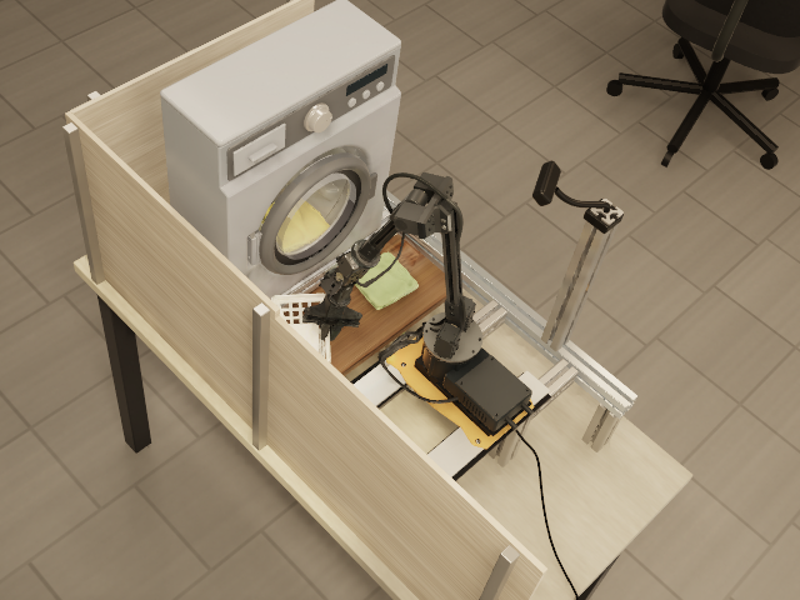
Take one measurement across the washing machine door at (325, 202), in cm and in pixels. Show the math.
True span ≈ 24.5 cm
Edges: (266, 267), (363, 161)
Span in pixels = √((363 - 266)² + (267 - 161)²) = 144 px
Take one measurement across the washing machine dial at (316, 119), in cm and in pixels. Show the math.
True span ≈ 4.8 cm
Edges: (306, 129), (328, 108)
Span in pixels = √((328 - 306)² + (129 - 108)²) = 30 px
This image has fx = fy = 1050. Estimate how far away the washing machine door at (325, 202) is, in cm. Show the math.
Distance = focal length × true span / span in pixels = 1050 × 24.5 / 144 = 178.6 cm
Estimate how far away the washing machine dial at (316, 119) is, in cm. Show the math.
Distance = focal length × true span / span in pixels = 1050 × 4.8 / 30 = 168.0 cm
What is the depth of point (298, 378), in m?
1.66
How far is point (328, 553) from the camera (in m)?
2.60
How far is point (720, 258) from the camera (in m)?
3.34
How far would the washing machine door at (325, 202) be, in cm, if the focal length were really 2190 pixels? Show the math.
Distance = focal length × true span / span in pixels = 2190 × 24.5 / 144 = 372.6 cm
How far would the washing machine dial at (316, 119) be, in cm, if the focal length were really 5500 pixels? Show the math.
Distance = focal length × true span / span in pixels = 5500 × 4.8 / 30 = 880.0 cm
